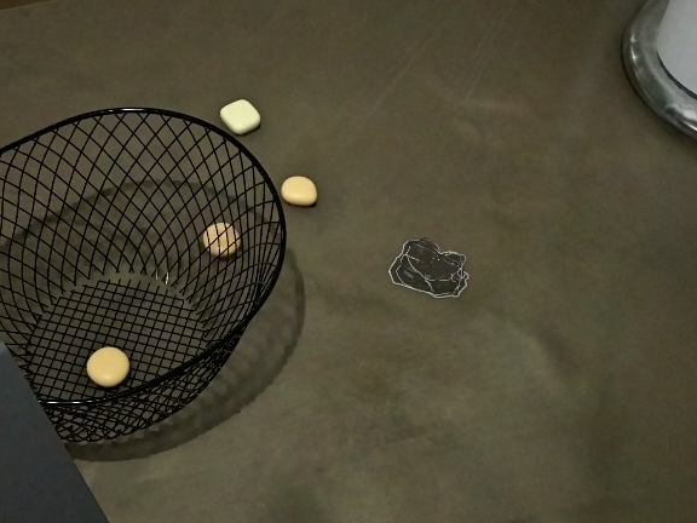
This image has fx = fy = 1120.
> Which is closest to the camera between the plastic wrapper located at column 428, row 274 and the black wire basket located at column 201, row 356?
black wire basket
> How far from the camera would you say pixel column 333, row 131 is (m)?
0.783
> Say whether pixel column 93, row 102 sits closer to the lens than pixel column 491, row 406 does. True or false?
false
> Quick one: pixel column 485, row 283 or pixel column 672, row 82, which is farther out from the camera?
pixel column 672, row 82
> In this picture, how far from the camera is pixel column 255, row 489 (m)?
0.613
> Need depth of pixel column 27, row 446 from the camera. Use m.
0.233
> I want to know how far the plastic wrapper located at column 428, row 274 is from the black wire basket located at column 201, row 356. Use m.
0.206
